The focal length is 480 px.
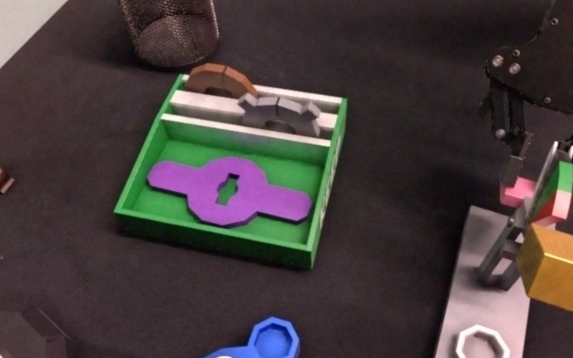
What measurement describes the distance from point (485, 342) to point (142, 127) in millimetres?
315

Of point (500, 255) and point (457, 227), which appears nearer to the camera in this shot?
point (500, 255)

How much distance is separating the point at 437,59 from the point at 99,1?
1.209ft

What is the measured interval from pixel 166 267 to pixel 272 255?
7.7 centimetres

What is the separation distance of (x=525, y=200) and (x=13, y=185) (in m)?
0.376

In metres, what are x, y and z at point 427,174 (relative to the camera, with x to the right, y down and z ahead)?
(0.112, -0.004, 0.374)

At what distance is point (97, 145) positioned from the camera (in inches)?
16.09

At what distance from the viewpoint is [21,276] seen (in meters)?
0.342

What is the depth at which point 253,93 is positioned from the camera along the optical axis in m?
0.373

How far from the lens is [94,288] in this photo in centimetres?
33.4

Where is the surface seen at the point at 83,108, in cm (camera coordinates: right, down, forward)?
(-18.3, -6.4, 43.5)

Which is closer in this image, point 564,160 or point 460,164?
point 564,160

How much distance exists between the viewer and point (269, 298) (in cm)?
32.2

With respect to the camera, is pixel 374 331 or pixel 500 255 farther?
pixel 374 331

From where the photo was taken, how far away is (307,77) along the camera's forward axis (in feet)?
1.457

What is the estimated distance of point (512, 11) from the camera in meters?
0.486

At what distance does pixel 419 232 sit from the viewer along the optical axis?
0.345 meters
